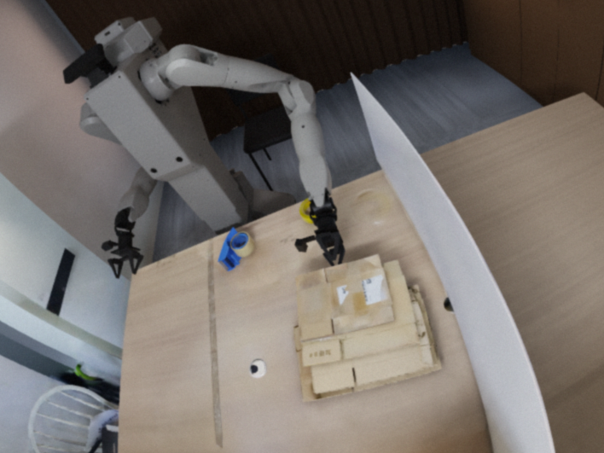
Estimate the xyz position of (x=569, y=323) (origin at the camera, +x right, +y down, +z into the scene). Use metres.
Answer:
(0.755, 0.256, 0.675)

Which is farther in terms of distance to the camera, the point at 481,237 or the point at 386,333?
the point at 481,237

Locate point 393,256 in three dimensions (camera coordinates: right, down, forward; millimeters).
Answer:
(291, 92, 1006)

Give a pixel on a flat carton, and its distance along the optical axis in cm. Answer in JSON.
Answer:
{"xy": [415, 357], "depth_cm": 72.3}

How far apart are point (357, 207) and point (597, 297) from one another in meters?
0.881

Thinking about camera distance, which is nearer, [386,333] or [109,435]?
[386,333]

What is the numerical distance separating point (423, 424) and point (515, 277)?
1.590 ft

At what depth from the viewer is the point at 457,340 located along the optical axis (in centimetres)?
78.2

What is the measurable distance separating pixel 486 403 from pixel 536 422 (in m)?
0.322

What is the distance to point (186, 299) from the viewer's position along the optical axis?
1.172 m

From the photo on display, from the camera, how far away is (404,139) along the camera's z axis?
0.722 m

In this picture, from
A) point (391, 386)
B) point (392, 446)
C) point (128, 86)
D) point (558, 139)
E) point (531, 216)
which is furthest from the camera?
point (558, 139)

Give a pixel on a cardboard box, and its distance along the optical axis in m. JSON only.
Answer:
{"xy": [332, 295], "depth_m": 0.888}

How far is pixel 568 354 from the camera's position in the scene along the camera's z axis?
0.631 m

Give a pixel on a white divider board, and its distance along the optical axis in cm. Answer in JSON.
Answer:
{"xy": [473, 310], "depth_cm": 61.5}

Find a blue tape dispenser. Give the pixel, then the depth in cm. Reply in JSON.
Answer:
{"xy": [229, 255], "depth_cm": 120.4}

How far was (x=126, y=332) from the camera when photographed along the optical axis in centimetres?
116.7

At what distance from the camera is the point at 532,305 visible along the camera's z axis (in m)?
0.751

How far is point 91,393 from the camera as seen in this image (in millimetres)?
1104

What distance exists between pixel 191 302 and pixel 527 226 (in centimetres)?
121.1

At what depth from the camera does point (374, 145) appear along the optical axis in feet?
3.894
